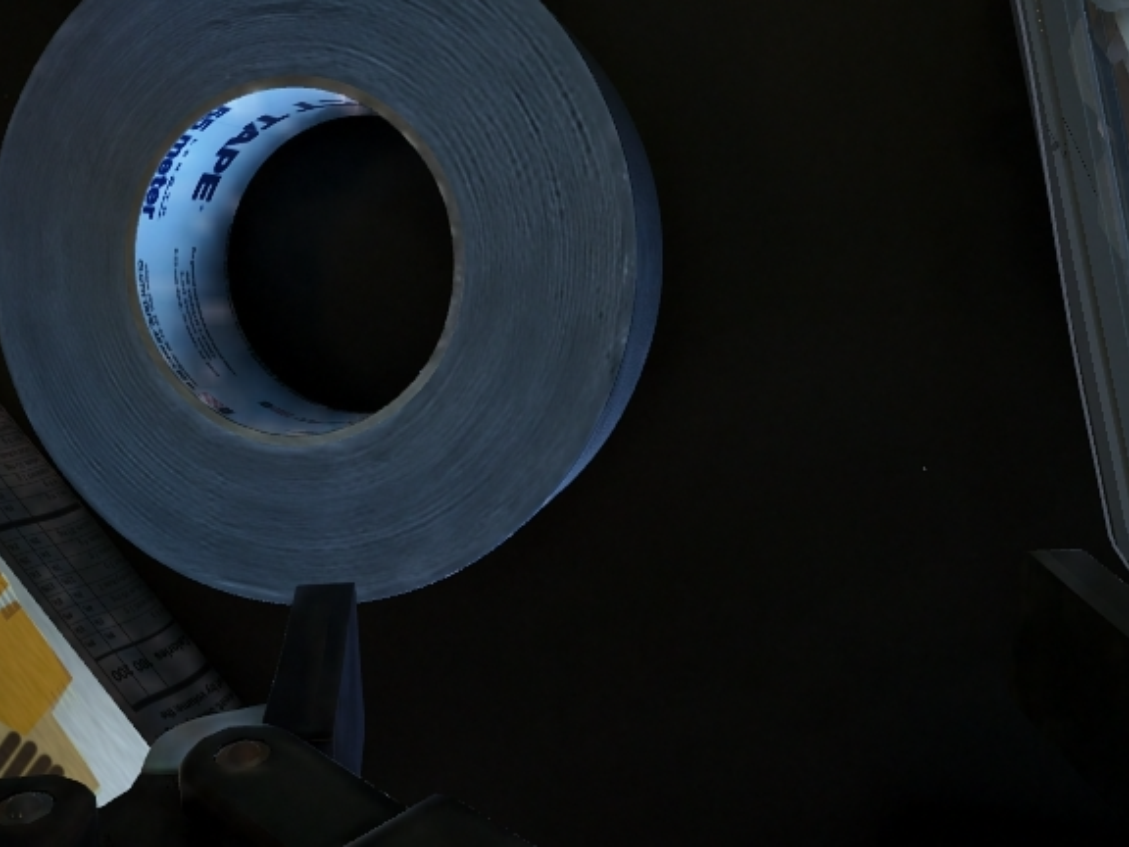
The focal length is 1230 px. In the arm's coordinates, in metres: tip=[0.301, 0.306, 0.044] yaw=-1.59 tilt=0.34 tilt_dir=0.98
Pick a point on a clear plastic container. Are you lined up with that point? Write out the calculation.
Clear plastic container: pixel (1112, 412)
Spot straight below the gripper: (724, 459)
Error right in the image ≈ 0.071 m
Error up in the image ≈ 0.017 m
Image right, in the arm's axes = (cos(yaw), sin(yaw)) = (cos(-1.59), sin(-1.59)) = (-0.019, -1.000)
Image up, in the arm's axes = (-sin(yaw), cos(yaw)) = (1.000, -0.019)
Move = error right × image right + error up × image up = 0.071 × (-0.019, -1.000) + 0.017 × (1.000, -0.019) = (0.016, -0.071) m
Target = tip + move = (0.301, 0.306) + (0.016, -0.071) = (0.317, 0.235) m
Length of the move = √(0.016² + (-0.071)²) = 0.073 m
Lined up (within 0.02 m)? 0.073 ≥ 0.02, so no
